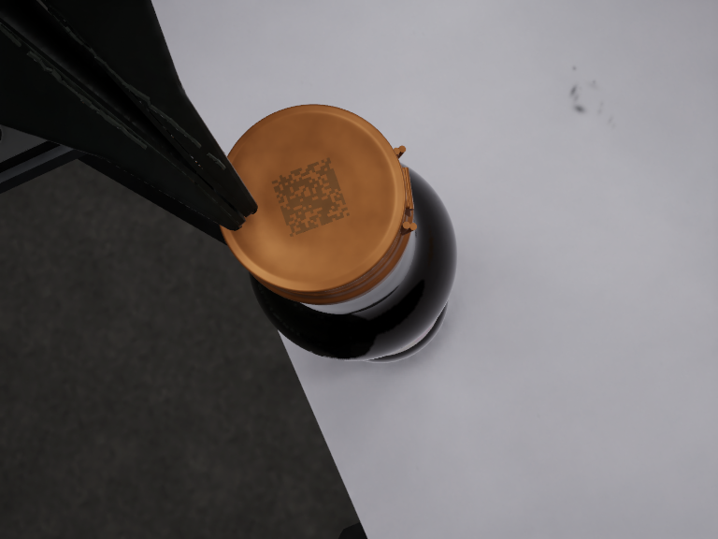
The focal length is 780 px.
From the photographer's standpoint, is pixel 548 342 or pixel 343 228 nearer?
pixel 343 228

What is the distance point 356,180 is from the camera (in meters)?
0.161

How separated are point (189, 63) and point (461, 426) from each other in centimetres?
23.6

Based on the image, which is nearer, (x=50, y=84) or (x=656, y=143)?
(x=50, y=84)

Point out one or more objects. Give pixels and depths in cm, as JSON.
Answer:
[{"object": "soy sauce bottle", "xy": [345, 293], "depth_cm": 17.1}]

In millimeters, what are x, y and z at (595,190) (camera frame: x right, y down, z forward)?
(118, -39, 390)

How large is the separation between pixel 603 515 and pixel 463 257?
139mm

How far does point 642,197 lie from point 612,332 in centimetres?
6.9

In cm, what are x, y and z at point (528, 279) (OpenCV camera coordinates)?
(8.4, 0.5, 38.8)

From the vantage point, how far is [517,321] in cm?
38.6

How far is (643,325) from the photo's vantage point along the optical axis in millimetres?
380

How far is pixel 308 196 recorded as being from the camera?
0.531 ft

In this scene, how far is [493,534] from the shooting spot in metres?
0.375

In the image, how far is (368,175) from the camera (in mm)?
161

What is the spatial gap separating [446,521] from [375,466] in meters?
0.043

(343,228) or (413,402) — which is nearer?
(343,228)

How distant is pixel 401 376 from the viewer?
388mm

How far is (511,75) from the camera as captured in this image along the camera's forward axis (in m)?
0.401
